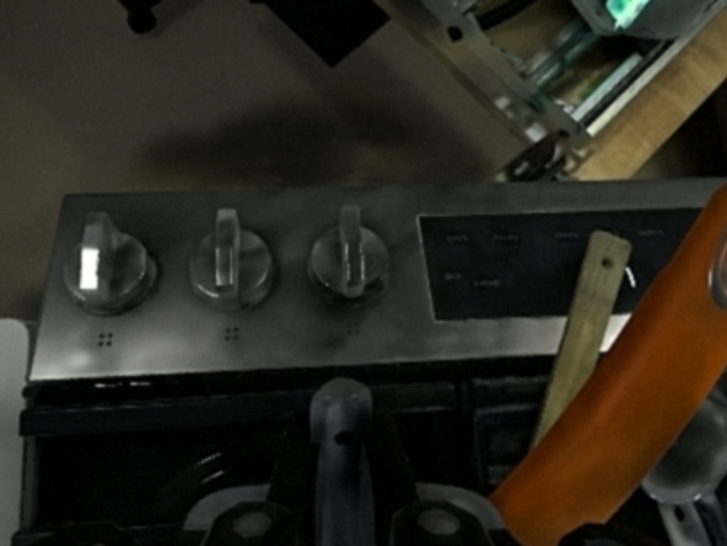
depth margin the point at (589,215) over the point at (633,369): 22 centimeters
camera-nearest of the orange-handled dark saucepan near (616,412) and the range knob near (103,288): the orange-handled dark saucepan
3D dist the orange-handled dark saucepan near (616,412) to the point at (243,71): 137 centimeters
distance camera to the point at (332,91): 134 centimeters
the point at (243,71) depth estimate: 131 centimeters
